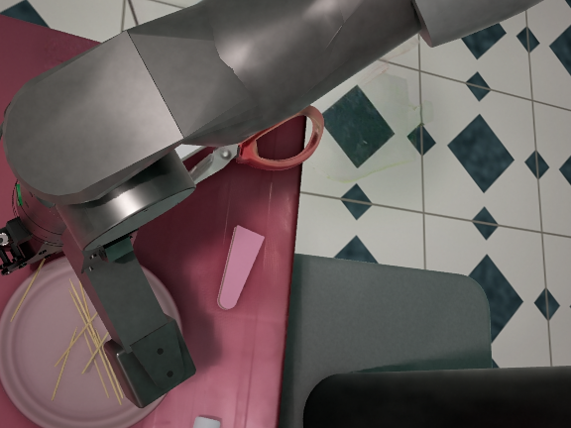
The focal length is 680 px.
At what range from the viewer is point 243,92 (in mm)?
304

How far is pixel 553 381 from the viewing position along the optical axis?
0.587 m

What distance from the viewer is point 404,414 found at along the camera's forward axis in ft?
2.437

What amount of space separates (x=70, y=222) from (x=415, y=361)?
818 mm

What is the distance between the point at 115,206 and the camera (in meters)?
0.321

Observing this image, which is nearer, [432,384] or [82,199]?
[82,199]

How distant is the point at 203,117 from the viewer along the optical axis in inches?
11.66

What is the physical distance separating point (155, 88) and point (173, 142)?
0.024 metres

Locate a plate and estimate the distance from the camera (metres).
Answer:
(47, 302), 0.581 metres

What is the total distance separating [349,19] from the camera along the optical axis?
0.305 metres

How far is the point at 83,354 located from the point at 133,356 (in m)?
0.171

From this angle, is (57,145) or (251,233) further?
(251,233)

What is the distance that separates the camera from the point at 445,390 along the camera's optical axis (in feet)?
2.313

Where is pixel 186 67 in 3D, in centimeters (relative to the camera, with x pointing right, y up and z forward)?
(-4.3, 6.3, 29.6)

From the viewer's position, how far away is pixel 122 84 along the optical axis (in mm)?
291

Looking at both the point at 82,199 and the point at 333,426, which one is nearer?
the point at 82,199

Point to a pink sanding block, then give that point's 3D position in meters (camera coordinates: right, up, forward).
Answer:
[232, 277], at (-0.050, -0.061, 0.648)

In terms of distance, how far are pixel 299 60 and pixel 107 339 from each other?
375 mm

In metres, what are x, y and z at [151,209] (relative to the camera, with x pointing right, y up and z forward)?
(-0.066, 0.002, 0.338)
